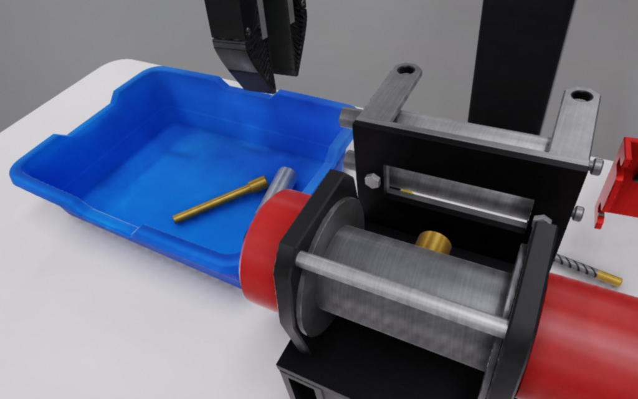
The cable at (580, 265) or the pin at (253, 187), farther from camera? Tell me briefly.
The pin is more distant.
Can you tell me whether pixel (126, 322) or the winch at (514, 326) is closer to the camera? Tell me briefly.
I'd say the winch at (514, 326).
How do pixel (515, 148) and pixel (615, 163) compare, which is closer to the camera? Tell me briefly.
Pixel (515, 148) is nearer the lens.
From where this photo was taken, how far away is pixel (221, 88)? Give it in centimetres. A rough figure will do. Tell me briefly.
Around 58 centimeters.
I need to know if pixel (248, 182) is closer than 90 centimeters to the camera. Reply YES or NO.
YES.
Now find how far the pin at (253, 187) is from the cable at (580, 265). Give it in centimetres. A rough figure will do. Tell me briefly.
The distance is about 33 centimeters.
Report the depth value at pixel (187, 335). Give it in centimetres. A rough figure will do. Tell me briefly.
Maybe 42 centimeters.
